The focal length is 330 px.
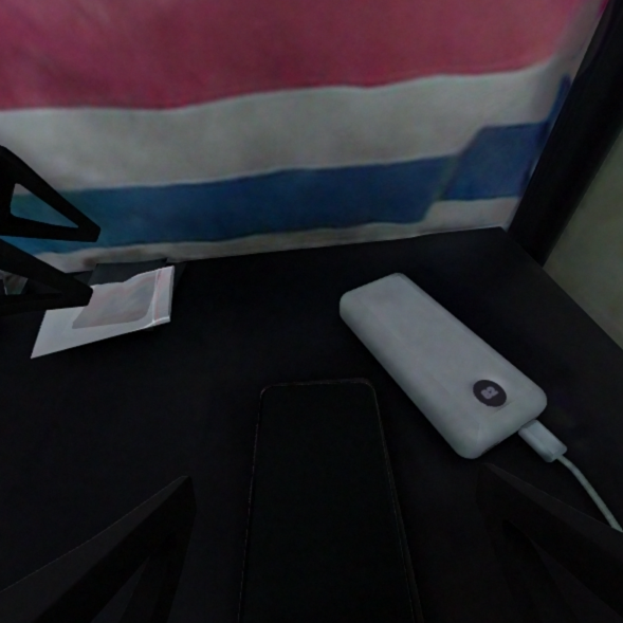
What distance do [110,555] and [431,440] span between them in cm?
19.2

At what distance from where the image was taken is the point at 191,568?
0.554 ft

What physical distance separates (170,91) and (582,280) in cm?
43.1

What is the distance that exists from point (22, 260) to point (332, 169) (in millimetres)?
229

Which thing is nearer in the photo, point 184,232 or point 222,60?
point 222,60

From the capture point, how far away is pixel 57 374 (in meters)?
0.26

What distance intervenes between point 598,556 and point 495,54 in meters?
0.32

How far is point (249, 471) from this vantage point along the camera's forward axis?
20.3 centimetres

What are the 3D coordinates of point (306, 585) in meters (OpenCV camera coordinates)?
(-0.002, 0.123, 0.145)

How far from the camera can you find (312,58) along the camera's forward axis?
0.22 m

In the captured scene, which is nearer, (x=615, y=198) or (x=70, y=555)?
(x=70, y=555)

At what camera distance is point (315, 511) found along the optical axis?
166 millimetres

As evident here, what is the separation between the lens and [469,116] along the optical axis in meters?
0.28

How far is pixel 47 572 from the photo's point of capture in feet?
0.19

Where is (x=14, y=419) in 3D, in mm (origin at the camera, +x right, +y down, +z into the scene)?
(-212, 78, 236)

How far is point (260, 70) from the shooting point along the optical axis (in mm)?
221

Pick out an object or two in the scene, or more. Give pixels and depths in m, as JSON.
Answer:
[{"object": "power bank plug", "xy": [537, 431], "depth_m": 0.194}, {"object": "small clear zip bag", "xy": [101, 321], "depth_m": 0.283}, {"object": "white power bank", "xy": [468, 417], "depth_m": 0.189}, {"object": "phone", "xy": [340, 607], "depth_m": 0.139}]

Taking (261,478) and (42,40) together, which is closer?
(261,478)
